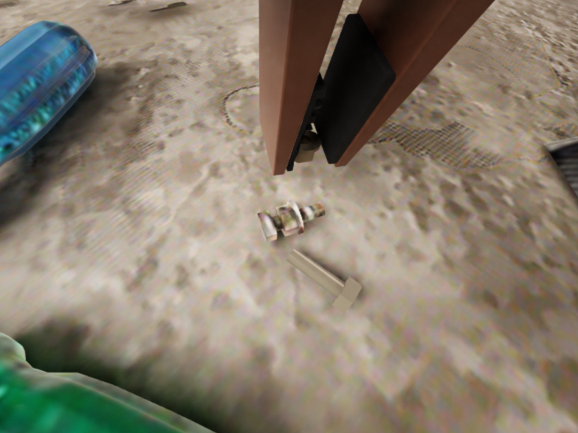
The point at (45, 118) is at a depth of 3 inches.
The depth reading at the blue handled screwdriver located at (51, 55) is 4 inches.
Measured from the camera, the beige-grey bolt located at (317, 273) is 3 inches away.
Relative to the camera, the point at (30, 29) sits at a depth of 3 inches.
